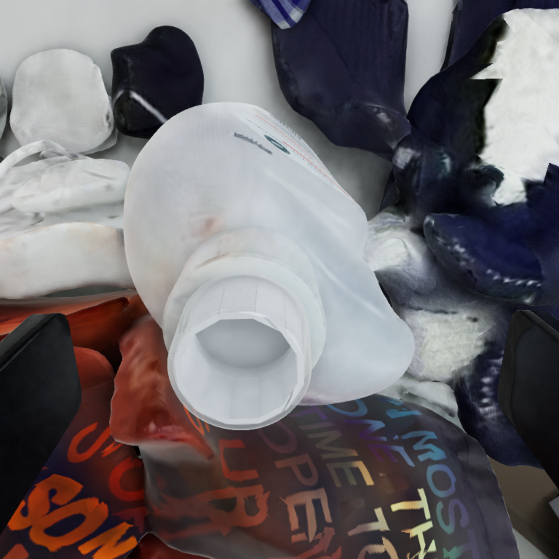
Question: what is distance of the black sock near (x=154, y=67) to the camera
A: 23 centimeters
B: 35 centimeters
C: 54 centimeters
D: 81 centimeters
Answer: B

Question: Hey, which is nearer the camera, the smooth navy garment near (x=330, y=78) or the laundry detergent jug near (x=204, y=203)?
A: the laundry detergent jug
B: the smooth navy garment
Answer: A

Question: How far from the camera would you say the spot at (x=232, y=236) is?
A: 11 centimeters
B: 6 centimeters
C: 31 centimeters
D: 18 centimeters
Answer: D

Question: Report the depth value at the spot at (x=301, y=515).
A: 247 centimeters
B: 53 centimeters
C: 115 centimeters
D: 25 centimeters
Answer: D

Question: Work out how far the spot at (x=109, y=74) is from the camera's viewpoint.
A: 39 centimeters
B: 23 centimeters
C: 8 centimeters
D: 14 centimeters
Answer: A

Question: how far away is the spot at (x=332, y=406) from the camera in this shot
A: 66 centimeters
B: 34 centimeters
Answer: B

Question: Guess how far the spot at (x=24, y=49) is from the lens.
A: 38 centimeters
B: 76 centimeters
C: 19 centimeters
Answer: A

